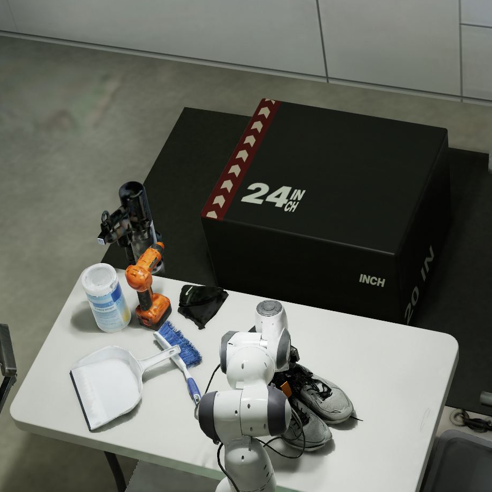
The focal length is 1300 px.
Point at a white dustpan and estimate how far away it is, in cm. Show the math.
Pixel: (98, 388)
Opposite edges: (77, 397), (180, 350)
Apparent size = sqrt((180 - 77)^2 + (397 - 350)^2) = 113 px
Physical size ≈ 33.3 cm
Distance = focal length * physical size / apparent size = 1300 * 33.3 / 113 = 383.1 cm
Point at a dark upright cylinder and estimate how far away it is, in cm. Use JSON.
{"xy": [132, 198], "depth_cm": 392.3}
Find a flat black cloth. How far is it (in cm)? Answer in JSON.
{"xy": [201, 311], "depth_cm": 397.5}
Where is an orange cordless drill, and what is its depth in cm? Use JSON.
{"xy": [156, 306], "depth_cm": 393.5}
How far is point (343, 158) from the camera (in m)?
4.83
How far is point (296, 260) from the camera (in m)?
4.73
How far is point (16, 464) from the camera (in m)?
4.75
